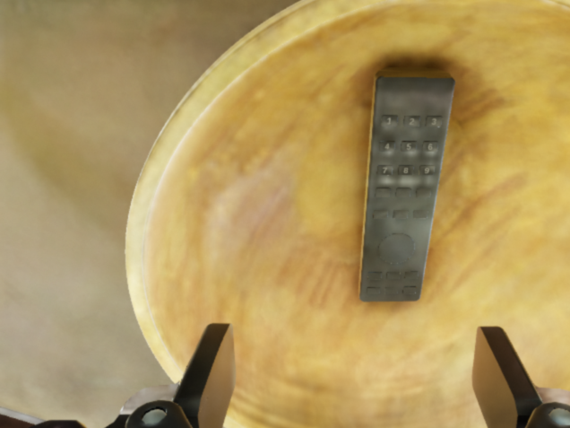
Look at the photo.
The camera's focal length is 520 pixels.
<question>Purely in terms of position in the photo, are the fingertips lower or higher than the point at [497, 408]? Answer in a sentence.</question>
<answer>The fingertips are higher in the photo.</answer>
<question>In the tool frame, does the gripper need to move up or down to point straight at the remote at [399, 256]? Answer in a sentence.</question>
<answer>In the tool frame, pointing straight at the remote at [399, 256] requires the gripper to move down.</answer>
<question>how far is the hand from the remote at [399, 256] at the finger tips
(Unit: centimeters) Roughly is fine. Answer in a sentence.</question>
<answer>The gap from the gripper tips to the remote at [399, 256] is around 18 cm.</answer>
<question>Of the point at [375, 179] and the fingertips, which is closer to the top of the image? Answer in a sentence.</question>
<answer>The point at [375, 179] is nearer the top of the image than the fingertips.</answer>
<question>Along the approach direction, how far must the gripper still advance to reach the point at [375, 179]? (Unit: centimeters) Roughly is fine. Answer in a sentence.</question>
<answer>The remaining forward travel before the fingers are even with the point at [375, 179] is 16 cm.</answer>
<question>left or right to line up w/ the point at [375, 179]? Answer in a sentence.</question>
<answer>Relative to the gripper, the point at [375, 179] is on the right.</answer>
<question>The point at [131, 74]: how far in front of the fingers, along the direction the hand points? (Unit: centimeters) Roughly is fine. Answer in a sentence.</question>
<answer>The point at [131, 74] lies ahead of the gripper tips, along the gripper axis, by 18 cm.</answer>
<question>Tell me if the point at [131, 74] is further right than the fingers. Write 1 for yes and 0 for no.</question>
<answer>0</answer>
